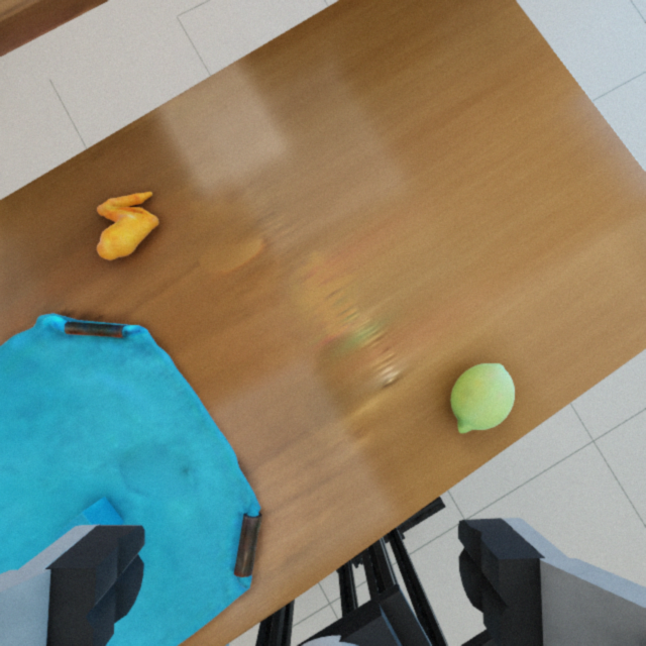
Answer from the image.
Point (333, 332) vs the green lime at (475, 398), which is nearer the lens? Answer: the green lime at (475, 398)
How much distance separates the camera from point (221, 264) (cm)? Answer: about 29.6 centimetres
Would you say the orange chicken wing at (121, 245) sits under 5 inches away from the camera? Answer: no
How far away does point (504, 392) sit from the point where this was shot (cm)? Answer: about 24.6 centimetres
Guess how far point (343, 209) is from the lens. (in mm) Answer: about 303 millimetres
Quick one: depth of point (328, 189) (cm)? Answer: about 30.4 centimetres
